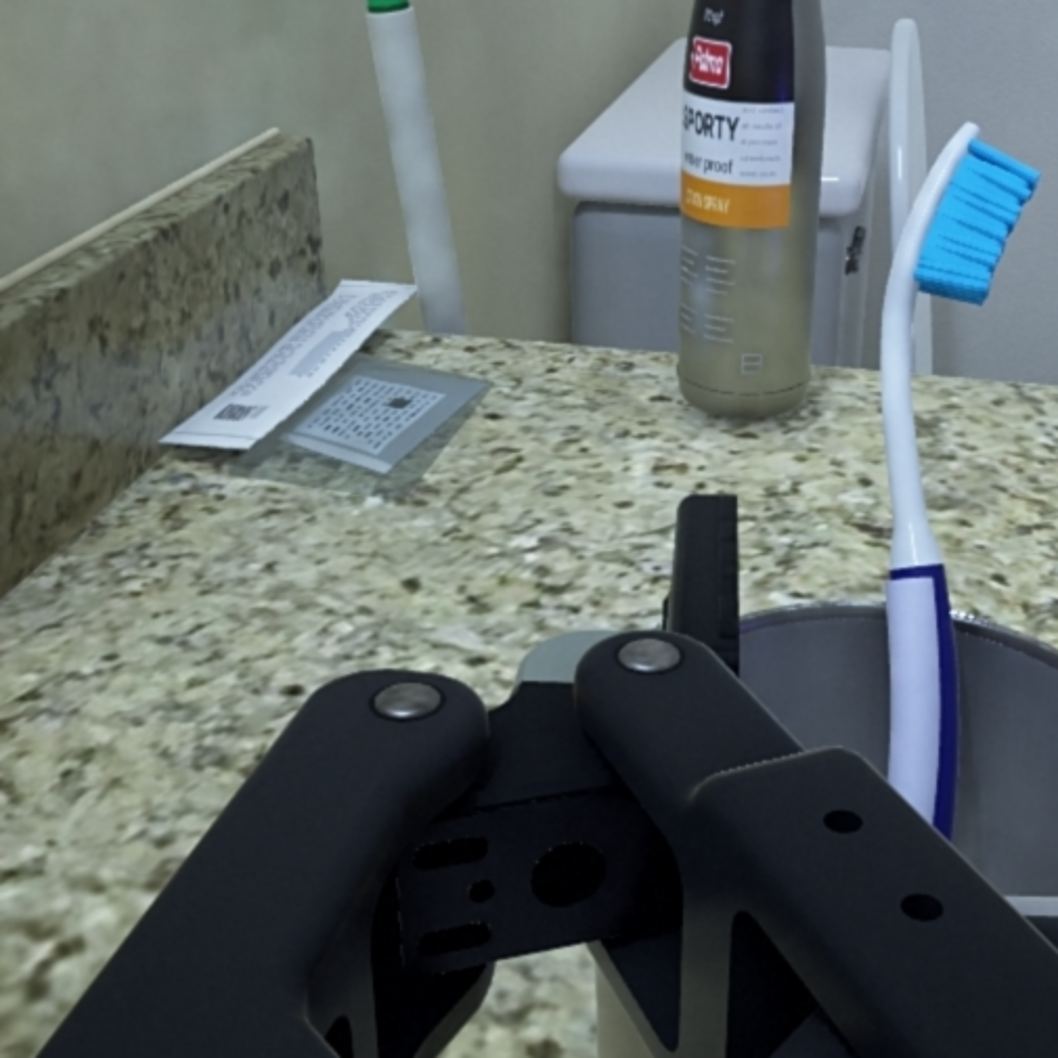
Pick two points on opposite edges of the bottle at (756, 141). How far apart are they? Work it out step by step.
Physical size ≈ 5.1 cm
Endpoints: (680, 138), (823, 145)
Size in the image = √((823 − 680)² + (145 − 138)²) = 143 px
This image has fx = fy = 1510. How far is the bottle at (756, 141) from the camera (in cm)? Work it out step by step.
Depth = focal length × physical size / size in the image = 1510 × 5.1 / 143 = 53.9 cm
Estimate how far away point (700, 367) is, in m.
0.575
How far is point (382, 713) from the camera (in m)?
0.113
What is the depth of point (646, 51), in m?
1.391
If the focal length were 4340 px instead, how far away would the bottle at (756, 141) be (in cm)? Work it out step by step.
Depth = focal length × physical size / size in the image = 4340 × 5.1 / 143 = 154.8 cm
